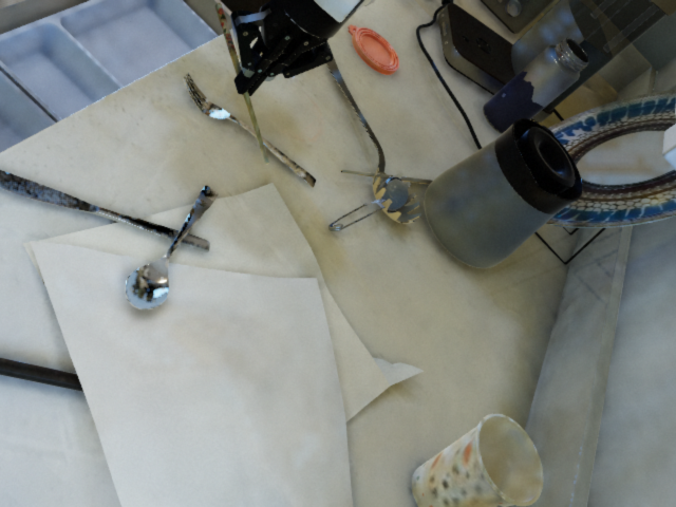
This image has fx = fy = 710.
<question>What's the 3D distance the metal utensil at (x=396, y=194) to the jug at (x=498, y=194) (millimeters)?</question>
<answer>131mm</answer>
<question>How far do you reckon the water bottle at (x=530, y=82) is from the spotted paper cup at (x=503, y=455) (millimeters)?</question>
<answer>721mm</answer>
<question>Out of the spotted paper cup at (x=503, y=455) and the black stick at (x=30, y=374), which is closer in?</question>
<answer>The black stick</answer>
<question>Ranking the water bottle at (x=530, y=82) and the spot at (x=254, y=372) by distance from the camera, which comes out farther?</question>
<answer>The water bottle at (x=530, y=82)</answer>
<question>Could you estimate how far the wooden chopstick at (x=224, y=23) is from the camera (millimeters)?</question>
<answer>832mm</answer>
